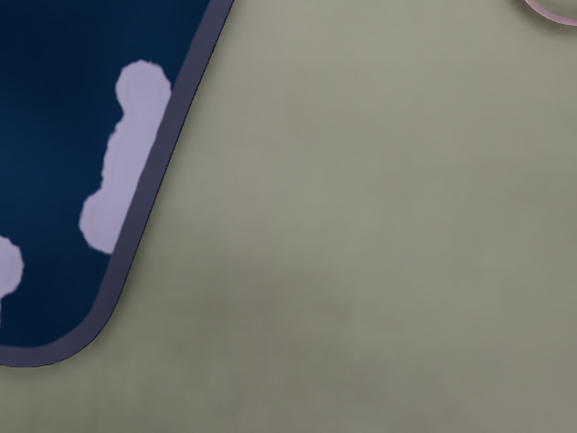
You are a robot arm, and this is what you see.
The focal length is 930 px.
From where this photo was taken, how far away is the surface at (x=430, y=318) (mm)? Just the number. 397
What distance is the surface at (x=263, y=6) from the camera at (mm)? Just the number. 374
Where along the depth axis is the surface at (x=254, y=355), counting from the camera (mm)? Just the number. 388
Tell me the distance from the viewpoint to the surface at (x=569, y=215). Give it in mm. Just the number. 402
Estimate the distance that separates the surface at (x=254, y=355) and the surface at (x=430, y=318). Give it in mm. Just the number. 76
Depth of the surface at (x=413, y=58) from the viewer (mm)? Just the number. 386
I'd like to know the distance between the surface at (x=180, y=317) and the surface at (x=192, y=323). Give it in mm. Just the number. 6
What's the distance to the surface at (x=192, y=323) from the camera position (mm)? Just the number. 382
